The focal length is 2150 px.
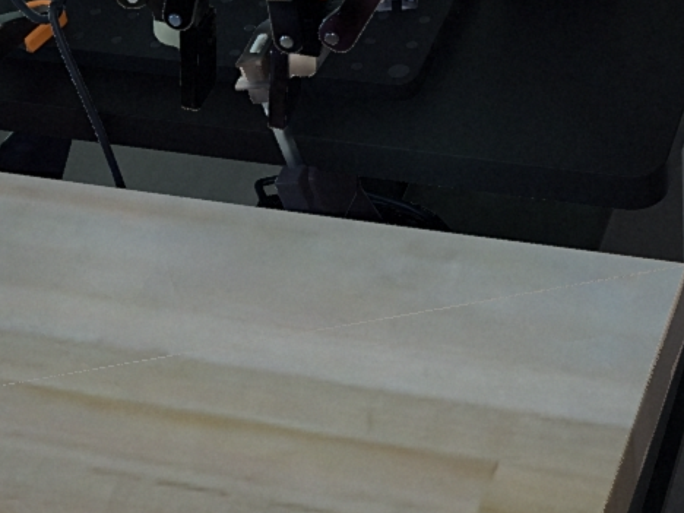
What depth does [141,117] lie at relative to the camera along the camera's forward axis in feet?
4.100

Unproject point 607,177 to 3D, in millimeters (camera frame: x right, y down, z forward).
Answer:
(144, -43, 1164)

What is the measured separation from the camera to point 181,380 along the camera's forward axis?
111.2 centimetres

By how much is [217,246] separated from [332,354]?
114 mm

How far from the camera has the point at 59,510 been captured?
105.5 cm

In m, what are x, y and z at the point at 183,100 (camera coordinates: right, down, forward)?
(-0.063, -0.062, 0.849)

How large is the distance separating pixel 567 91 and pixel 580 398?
225mm

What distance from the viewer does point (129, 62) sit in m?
1.277

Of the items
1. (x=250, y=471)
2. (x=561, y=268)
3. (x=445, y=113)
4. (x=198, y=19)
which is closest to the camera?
(x=198, y=19)

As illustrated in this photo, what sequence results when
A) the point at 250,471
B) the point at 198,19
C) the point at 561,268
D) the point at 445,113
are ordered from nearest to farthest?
the point at 198,19 → the point at 250,471 → the point at 561,268 → the point at 445,113

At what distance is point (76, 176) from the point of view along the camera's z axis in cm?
244.6

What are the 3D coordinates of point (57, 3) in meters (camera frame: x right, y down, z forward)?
(-0.163, -0.145, 1.234)

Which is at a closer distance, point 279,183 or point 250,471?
point 250,471

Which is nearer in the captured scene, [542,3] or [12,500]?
[12,500]

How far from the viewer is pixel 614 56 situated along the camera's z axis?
1240 mm

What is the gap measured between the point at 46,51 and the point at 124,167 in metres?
1.156

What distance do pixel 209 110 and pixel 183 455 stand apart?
0.830 feet

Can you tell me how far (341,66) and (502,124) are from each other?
10.4 centimetres

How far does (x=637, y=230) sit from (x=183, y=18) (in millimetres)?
877

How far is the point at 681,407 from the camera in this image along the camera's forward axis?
1.920m

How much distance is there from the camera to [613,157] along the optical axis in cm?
117.2

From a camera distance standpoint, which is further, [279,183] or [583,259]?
[279,183]

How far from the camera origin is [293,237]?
1186 millimetres
